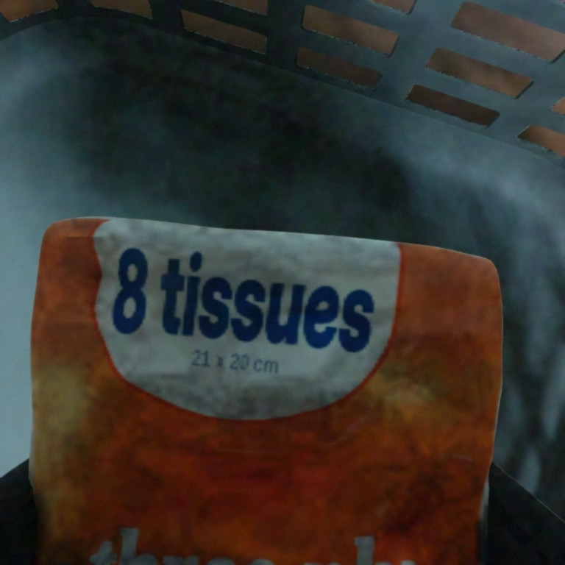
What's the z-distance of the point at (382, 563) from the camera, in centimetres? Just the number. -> 7.3
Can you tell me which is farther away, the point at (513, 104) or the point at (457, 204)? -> point at (457, 204)
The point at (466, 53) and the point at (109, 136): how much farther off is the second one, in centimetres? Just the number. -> 5.7
